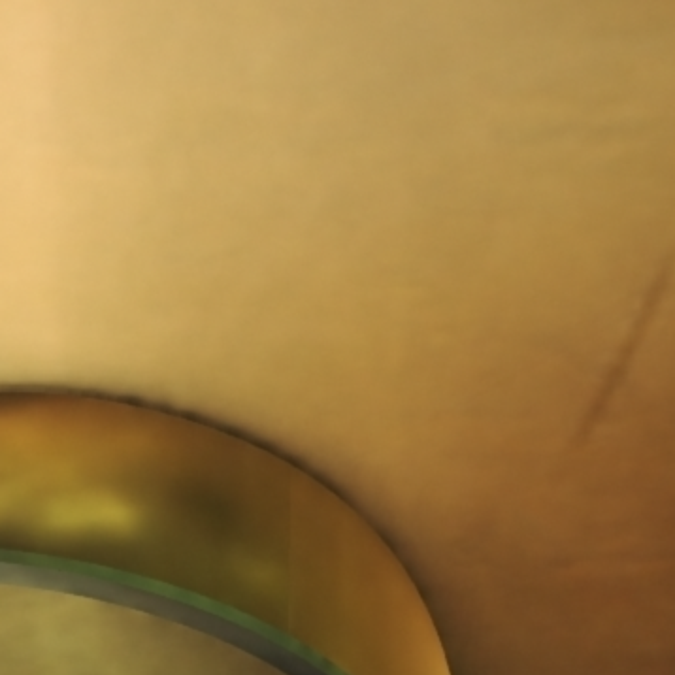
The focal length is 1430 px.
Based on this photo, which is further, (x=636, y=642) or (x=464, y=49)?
(x=636, y=642)

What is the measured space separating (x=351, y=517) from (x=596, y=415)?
2.5 centimetres

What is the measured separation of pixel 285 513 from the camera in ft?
0.41

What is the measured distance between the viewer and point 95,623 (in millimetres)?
141

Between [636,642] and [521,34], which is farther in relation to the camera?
[636,642]

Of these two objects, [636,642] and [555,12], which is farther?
[636,642]

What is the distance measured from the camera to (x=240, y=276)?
5.04 inches

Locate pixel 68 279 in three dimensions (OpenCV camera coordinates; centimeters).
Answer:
(-2.4, -0.5, 12.8)

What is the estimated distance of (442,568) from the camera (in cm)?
13.9

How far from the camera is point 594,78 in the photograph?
0.12 metres

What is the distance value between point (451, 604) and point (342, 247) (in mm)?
38

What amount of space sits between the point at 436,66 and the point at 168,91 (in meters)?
0.02

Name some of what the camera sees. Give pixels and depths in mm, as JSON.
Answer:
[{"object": "hollow ring", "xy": [25, 496], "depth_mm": 114}]

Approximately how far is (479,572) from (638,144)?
44 mm

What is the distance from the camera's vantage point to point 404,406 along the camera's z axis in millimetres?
132

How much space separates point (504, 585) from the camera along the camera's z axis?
0.456ft

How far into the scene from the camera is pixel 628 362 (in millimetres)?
131

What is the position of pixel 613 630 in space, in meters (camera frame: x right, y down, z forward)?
(0.027, 0.029, 0.141)
